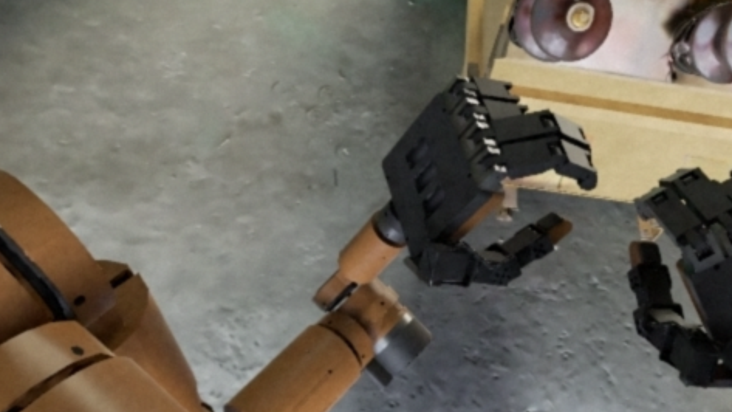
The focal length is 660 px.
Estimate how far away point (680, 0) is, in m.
1.285
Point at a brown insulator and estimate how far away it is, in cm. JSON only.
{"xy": [554, 16], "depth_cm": 104.2}
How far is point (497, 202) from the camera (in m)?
0.611
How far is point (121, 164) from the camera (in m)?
1.775
